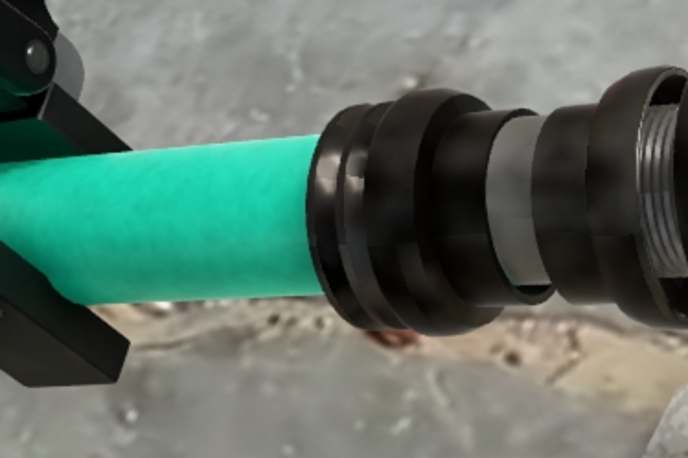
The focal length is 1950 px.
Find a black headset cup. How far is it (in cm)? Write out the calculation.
Location: (411, 210)
Opposite edges: (443, 88), (466, 334)
Apparent span = √((466 − 443)² + (334 − 88)²) = 247 px
Real span ≈ 3.8 cm
Depth = focal length × real span / apparent span = 1950 × 3.8 / 247 = 30.0 cm
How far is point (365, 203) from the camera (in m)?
0.287
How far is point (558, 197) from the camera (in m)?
0.277
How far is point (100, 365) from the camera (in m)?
0.334
